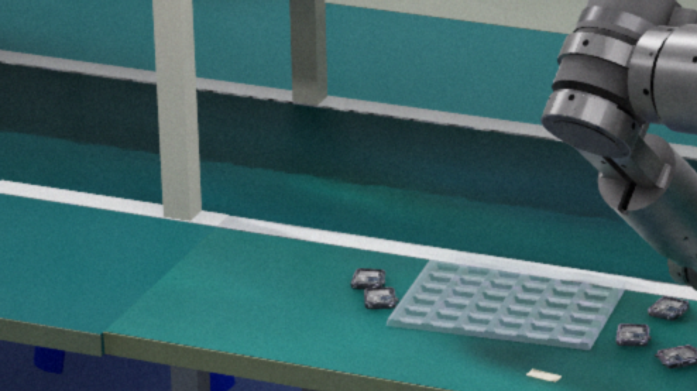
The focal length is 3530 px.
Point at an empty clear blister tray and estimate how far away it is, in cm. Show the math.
Location: (467, 304)
Opposite edges: (406, 292), (609, 316)
Apparent span = sqrt((609 - 406)**2 + (316 - 292)**2) = 204 px
Actual span ~ 26.7 cm
Depth = focal length * actual span / apparent span = 3530 * 26.7 / 204 = 462.0 cm
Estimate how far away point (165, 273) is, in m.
4.601
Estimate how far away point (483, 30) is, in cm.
537.0
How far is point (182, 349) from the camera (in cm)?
441.3
